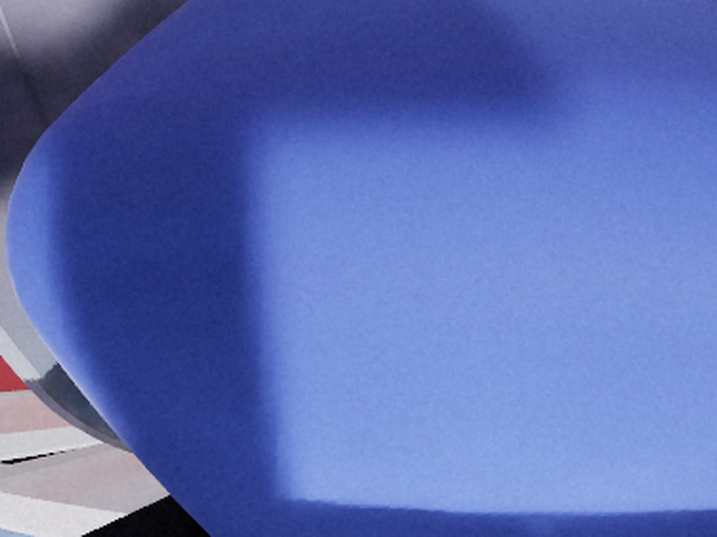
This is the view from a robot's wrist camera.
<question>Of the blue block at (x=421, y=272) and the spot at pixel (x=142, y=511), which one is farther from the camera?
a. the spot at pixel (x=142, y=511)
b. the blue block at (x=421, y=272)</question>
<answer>a</answer>
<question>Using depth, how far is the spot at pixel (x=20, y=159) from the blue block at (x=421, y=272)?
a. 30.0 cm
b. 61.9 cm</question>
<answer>a</answer>
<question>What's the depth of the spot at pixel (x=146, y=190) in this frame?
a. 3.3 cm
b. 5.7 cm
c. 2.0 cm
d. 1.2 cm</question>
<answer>a</answer>
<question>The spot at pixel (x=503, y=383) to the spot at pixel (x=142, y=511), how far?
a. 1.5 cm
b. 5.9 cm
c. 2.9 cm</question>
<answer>b</answer>
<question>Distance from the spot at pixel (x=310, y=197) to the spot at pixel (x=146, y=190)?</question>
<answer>1.0 cm</answer>
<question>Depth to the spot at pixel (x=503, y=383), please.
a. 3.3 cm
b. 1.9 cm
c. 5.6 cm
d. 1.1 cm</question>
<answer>a</answer>
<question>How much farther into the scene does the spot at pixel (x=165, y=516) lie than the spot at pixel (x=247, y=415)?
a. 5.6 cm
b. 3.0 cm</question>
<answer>b</answer>
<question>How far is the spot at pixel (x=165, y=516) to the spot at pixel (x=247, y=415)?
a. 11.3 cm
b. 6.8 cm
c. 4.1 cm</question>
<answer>c</answer>
